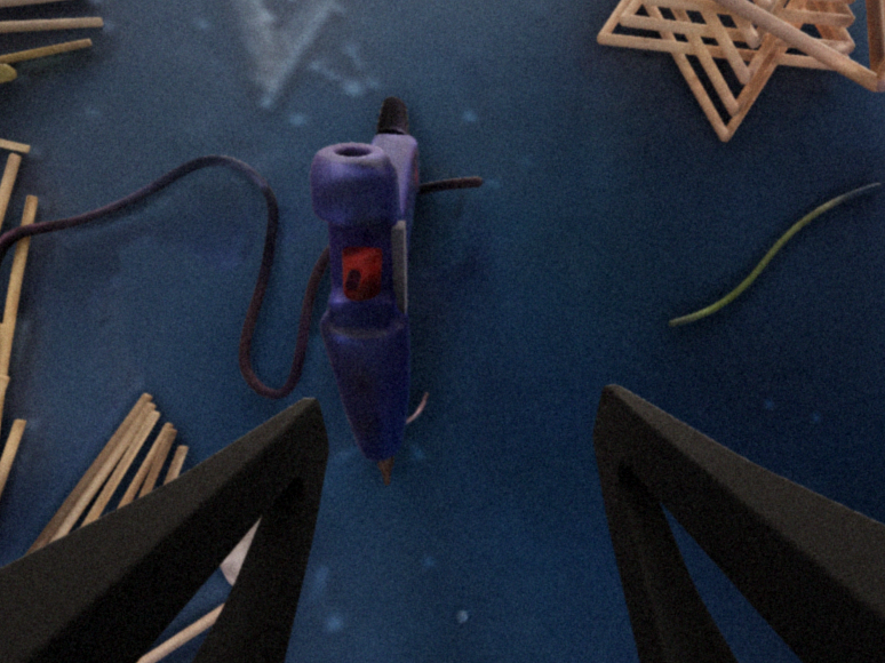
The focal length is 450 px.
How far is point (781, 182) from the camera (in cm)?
21.7
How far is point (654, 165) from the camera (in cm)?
21.6
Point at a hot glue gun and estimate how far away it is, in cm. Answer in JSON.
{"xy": [379, 207], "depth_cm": 11.2}
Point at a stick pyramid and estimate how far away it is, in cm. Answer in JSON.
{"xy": [884, 63], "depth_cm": 17.4}
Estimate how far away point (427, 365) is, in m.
0.199
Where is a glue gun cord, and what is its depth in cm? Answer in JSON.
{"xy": [189, 166], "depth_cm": 20.3}
